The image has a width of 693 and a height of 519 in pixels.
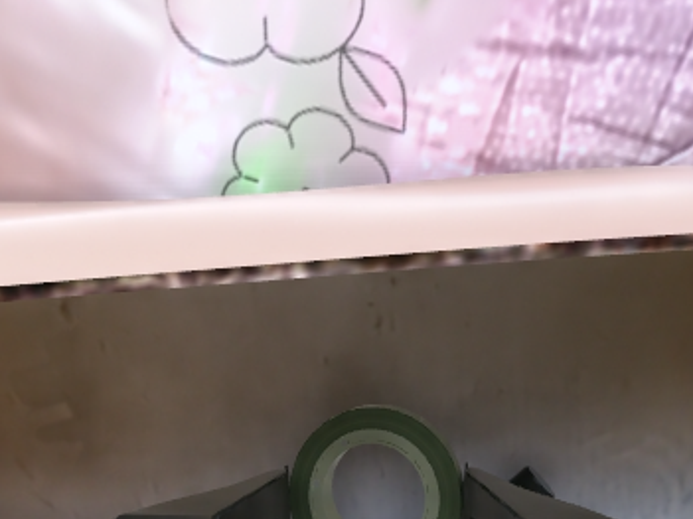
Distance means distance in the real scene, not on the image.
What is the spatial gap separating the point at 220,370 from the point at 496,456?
0.094 metres

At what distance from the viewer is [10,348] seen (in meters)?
0.210

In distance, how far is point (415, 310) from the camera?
202mm

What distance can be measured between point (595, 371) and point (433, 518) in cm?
7.3

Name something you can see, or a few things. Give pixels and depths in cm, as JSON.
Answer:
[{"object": "green tape roll", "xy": [316, 502], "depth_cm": 17.8}]

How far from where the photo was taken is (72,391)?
211mm

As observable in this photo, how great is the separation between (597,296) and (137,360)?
0.480 ft

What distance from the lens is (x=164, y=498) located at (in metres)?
0.215

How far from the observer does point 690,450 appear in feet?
0.668

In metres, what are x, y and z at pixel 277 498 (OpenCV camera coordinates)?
(-0.018, 0.061, 0.165)

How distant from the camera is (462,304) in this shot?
20.1 centimetres

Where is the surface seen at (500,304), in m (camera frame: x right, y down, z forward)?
(0.048, 0.014, 0.201)

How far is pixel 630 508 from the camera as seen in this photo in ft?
0.683

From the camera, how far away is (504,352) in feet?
0.665

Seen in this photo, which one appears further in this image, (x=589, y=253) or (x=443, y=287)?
(x=443, y=287)

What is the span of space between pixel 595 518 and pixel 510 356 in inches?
3.57

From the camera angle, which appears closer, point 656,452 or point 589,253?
point 589,253
